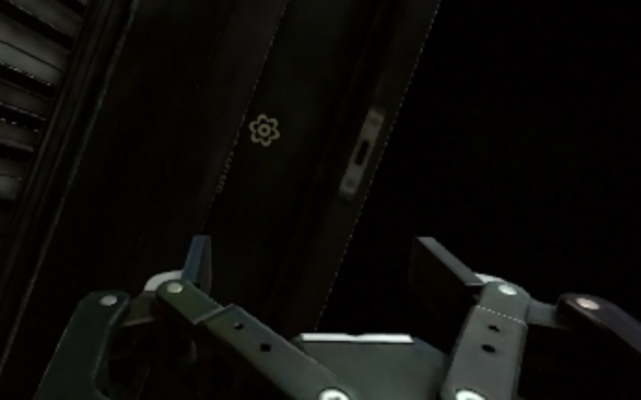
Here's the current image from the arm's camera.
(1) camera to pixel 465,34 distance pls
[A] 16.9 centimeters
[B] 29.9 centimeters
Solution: B
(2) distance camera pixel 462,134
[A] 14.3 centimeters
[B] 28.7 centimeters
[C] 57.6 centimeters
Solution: B
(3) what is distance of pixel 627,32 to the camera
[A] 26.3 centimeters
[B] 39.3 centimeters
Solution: A
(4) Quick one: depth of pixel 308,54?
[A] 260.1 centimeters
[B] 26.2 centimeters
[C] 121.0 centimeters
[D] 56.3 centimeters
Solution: B
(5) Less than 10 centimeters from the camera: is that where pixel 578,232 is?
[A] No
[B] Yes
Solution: A
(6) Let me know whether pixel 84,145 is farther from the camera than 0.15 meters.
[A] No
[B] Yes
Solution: B
